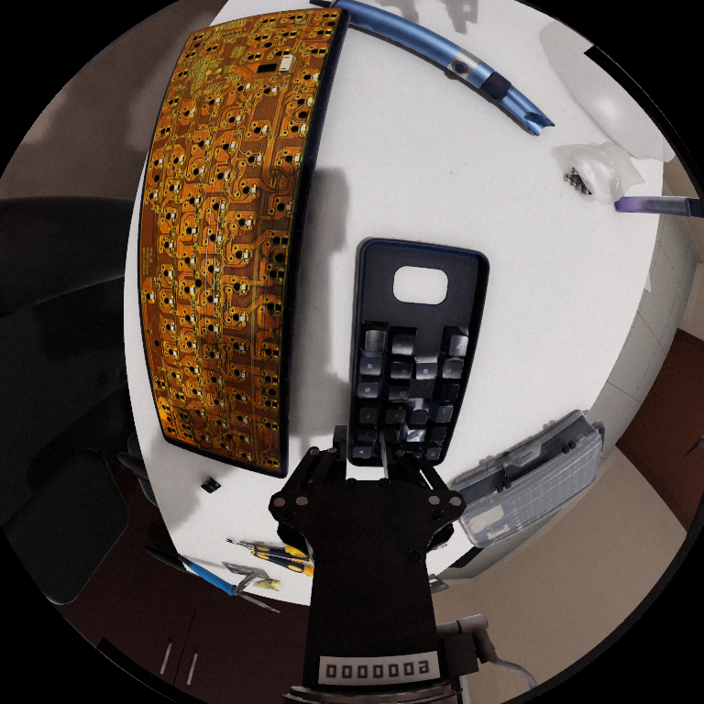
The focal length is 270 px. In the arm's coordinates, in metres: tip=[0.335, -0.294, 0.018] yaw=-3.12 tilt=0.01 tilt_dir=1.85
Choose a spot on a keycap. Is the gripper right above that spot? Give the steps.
Keycap: pixel (419, 405)
Going straight down, the gripper lands at: (364, 421)
Error right in the image ≈ 0.038 m
Error up in the image ≈ 0.013 m
Image right, in the arm's axes = (cos(yaw), sin(yaw)) = (cos(-3.12), sin(-3.12)) = (-1.000, -0.022)
Image up, in the arm's axes = (-sin(yaw), cos(yaw)) = (0.022, -1.000)
Move = error right × image right + error up × image up = 0.038 × (-1.000, -0.022) + 0.013 × (0.022, -1.000) = (-0.038, -0.014) m
Target = tip + move = (0.335, -0.294) + (-0.038, -0.014) = (0.297, -0.308) m
Length of the move = √((-0.038)² + (-0.014)²) = 0.040 m
Lined up (within 0.02 m)? 0.040 ≥ 0.02, so no
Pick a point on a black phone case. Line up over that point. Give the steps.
Black phone case: pixel (380, 308)
Going straight down, the gripper lands at: (364, 421)
Error right in the image ≈ 0.006 m
Error up in the image ≈ 0.080 m
Image right, in the arm's axes = (cos(yaw), sin(yaw)) = (cos(-3.12), sin(-3.12)) = (-1.000, -0.022)
Image up, in the arm's axes = (-sin(yaw), cos(yaw)) = (0.022, -1.000)
Move = error right × image right + error up × image up = 0.006 × (-1.000, -0.022) + 0.080 × (0.022, -1.000) = (-0.004, -0.080) m
Target = tip + move = (0.335, -0.294) + (-0.004, -0.080) = (0.331, -0.374) m
Length of the move = √((-0.004)² + (-0.080)²) = 0.080 m
Lined up before the move (within 0.02 m)? 0.080 ≥ 0.02, so no
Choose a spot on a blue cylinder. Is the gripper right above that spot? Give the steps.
Blue cylinder: pixel (500, 89)
Going straight down, the gripper lands at: (364, 421)
Error right in the image ≈ 0.075 m
Error up in the image ≈ 0.239 m
Image right, in the arm's axes = (cos(yaw), sin(yaw)) = (cos(-3.12), sin(-3.12)) = (-1.000, -0.022)
Image up, in the arm's axes = (-sin(yaw), cos(yaw)) = (0.022, -1.000)
Move = error right × image right + error up × image up = 0.075 × (-1.000, -0.022) + 0.239 × (0.022, -1.000) = (-0.070, -0.241) m
Target = tip + move = (0.335, -0.294) + (-0.070, -0.241) = (0.265, -0.535) m
Length of the move = √((-0.070)² + (-0.241)²) = 0.251 m
Lined up (within 0.02 m)? 0.251 ≥ 0.02, so no
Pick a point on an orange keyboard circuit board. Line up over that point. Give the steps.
Orange keyboard circuit board: pixel (157, 315)
Going straight down, the gripper lands at: (364, 421)
Error right in the image ≈ -0.150 m
Error up in the image ≈ 0.076 m
Image right, in the arm's axes = (cos(yaw), sin(yaw)) = (cos(-3.12), sin(-3.12)) = (-1.000, -0.022)
Image up, in the arm's axes = (-sin(yaw), cos(yaw)) = (0.022, -1.000)
Move = error right × image right + error up × image up = -0.150 × (-1.000, -0.022) + 0.076 × (0.022, -1.000) = (0.152, -0.073) m
Target = tip + move = (0.335, -0.294) + (0.152, -0.073) = (0.487, -0.367) m
Length of the move = √(0.152² + (-0.073)²) = 0.169 m
Lined up before the move (within 0.02 m)? 0.169 ≥ 0.02, so no
